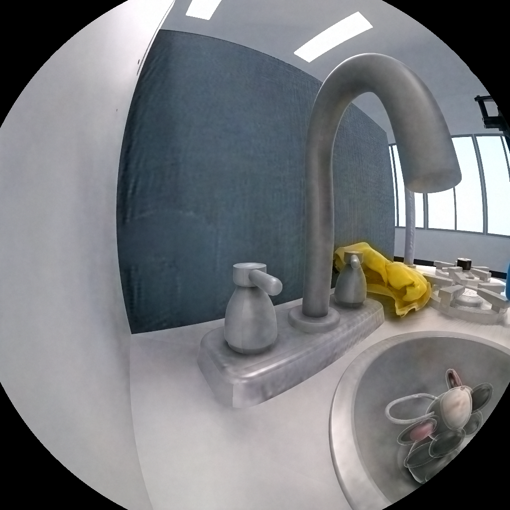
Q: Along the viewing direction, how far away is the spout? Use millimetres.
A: 29 millimetres
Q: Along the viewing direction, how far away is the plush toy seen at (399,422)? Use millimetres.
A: 57 millimetres
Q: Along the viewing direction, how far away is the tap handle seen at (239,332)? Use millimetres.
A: 88 millimetres
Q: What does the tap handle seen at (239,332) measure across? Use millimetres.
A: 24 millimetres
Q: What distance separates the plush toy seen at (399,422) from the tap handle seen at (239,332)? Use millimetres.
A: 105 millimetres
